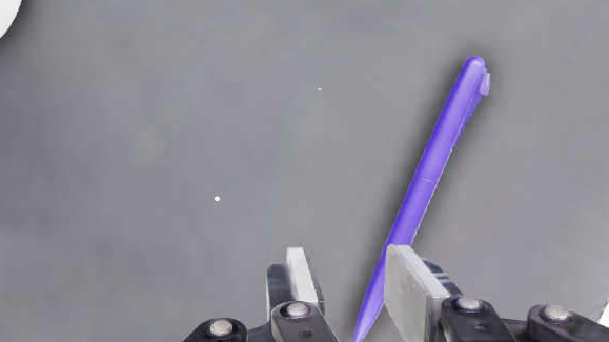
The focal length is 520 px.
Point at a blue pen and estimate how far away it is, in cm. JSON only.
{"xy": [473, 68], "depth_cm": 20.8}
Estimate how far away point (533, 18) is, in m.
0.211
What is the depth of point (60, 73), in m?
0.218
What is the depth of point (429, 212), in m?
0.236
